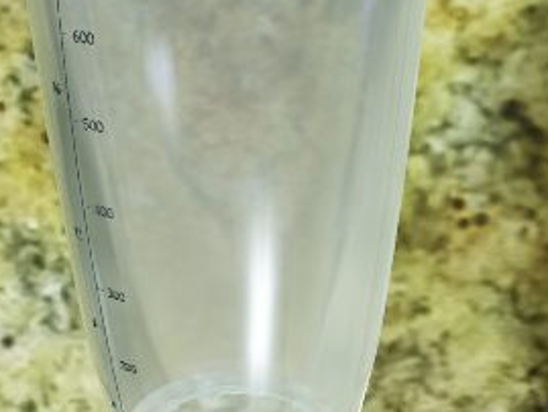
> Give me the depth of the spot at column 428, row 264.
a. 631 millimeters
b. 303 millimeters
b.
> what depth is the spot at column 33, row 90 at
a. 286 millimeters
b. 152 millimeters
a.
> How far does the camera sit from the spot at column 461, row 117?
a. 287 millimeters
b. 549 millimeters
a.
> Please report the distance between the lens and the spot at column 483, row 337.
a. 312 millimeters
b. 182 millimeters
a.
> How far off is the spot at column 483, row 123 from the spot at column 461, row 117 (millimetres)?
7 millimeters.
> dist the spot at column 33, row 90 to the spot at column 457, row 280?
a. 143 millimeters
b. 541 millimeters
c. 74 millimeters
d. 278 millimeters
a.
